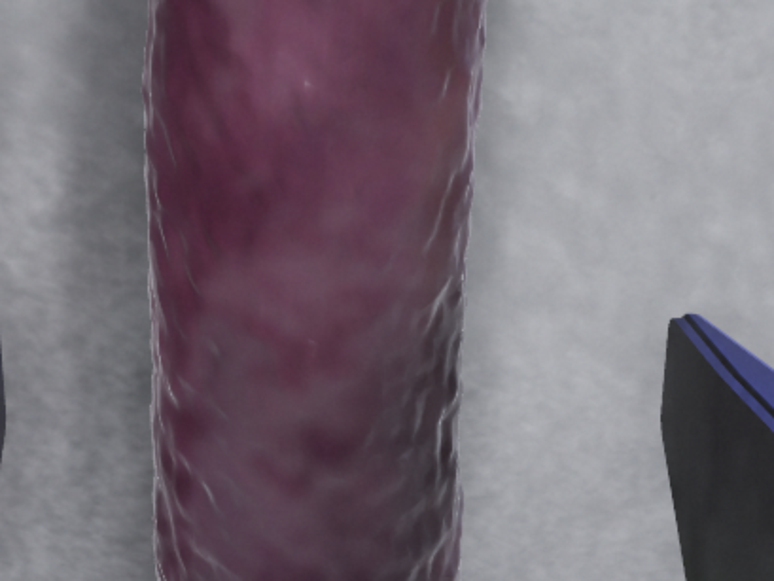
Is the spot at (112,188) located on the left relative to the gripper in this image?
Yep.

In gripper-forward terms, how far away is the spot at (112,188) from the tips (millimetres)?
40 mm.

